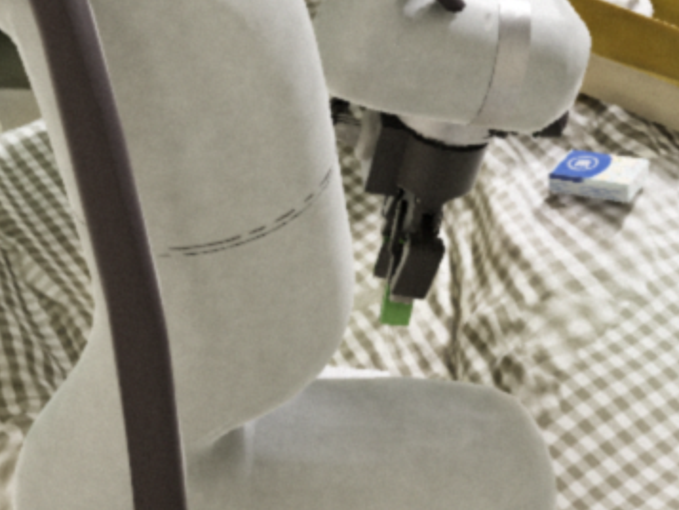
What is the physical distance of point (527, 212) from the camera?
1.378 meters

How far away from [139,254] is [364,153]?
0.688 m

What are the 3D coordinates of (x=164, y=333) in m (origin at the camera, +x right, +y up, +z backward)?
(-0.058, -0.026, -0.512)

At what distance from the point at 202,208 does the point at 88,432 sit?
0.156 m

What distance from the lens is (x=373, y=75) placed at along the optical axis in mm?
1003

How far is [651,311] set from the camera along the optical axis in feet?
4.240

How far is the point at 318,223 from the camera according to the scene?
0.607 metres

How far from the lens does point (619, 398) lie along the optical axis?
1.228m

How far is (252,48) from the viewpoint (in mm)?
552

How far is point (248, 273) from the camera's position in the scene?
0.595m

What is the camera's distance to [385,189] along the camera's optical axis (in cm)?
119.0

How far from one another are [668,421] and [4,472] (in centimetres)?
50.9

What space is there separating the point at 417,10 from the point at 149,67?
47.7cm

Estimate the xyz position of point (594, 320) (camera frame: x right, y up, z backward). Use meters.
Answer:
(0.205, -0.053, -1.283)

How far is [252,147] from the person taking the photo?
56.5 cm

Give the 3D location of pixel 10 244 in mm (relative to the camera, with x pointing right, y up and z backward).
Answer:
(-319, 10, -1495)
